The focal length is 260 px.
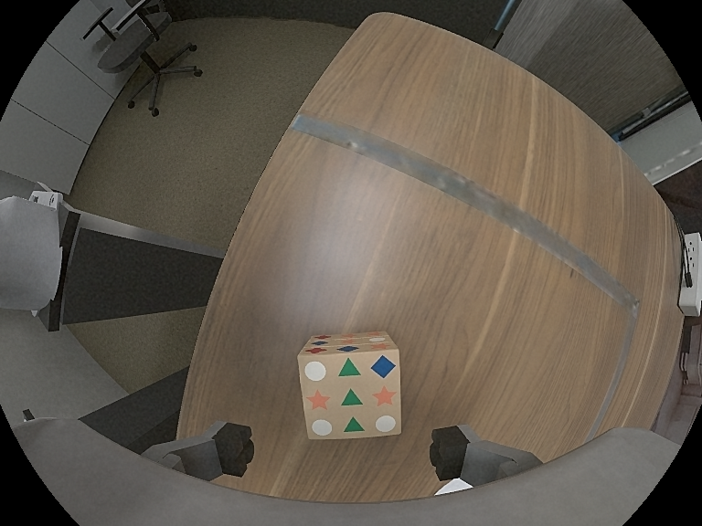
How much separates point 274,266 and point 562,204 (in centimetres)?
27.9

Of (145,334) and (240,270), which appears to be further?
(145,334)

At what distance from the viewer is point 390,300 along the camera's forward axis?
0.19 metres

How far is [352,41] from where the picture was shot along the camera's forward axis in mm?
212

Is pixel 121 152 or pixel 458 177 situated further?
pixel 121 152

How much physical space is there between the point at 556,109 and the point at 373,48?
230mm

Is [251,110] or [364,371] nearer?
[364,371]

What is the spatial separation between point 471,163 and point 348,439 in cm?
25.9

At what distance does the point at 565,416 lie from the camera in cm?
18.1

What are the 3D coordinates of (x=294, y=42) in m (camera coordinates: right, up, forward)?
(-0.343, 1.348, 1.164)

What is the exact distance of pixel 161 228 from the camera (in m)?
1.08

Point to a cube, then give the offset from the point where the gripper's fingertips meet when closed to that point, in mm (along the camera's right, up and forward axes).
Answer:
(366, 381), offset (13, 10, 43)

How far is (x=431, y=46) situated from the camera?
8.34 inches

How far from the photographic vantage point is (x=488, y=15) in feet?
2.38

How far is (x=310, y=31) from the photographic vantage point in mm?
1173

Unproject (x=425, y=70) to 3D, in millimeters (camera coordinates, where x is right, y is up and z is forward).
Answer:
(76, 197, 208)

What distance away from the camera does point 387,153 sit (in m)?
0.20

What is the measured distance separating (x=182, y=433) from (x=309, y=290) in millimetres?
201
